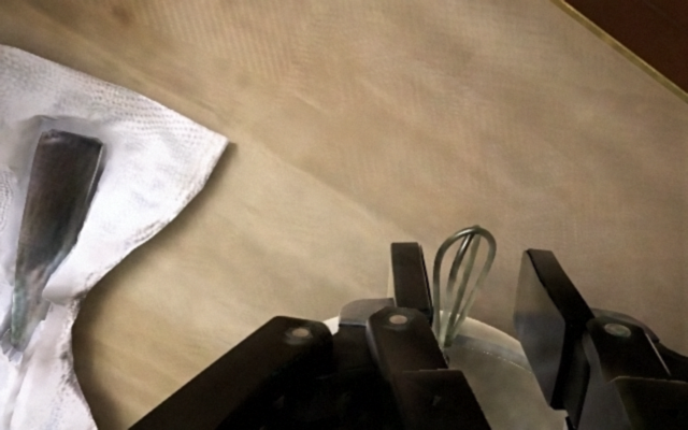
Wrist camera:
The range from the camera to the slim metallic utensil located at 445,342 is 19.5 cm.
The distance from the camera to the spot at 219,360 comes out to 11.2 cm.
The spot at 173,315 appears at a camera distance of 26.5 cm.
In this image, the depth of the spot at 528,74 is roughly 21.7 cm.
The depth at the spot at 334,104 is 22.4 cm.
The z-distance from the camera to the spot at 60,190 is 23.1 cm.
